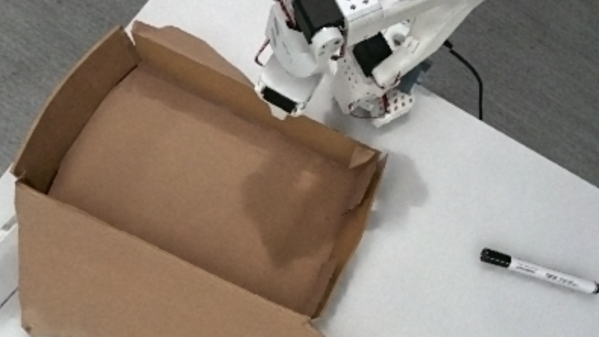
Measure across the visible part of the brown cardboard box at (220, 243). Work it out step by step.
Physical size ≈ 32.8 cm
Endpoints: (24, 139), (328, 301)
Size in the image = √((328 − 24)² + (301 − 139)²) = 344 px
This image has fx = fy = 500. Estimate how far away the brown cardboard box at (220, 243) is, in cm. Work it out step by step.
Depth = focal length × physical size / size in the image = 500 × 32.8 / 344 = 47.7 cm
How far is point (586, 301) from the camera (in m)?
0.589
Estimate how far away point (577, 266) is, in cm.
60.0
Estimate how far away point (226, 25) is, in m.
0.606
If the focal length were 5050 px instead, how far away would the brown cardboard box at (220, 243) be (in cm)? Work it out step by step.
Depth = focal length × physical size / size in the image = 5050 × 32.8 / 344 = 481.5 cm
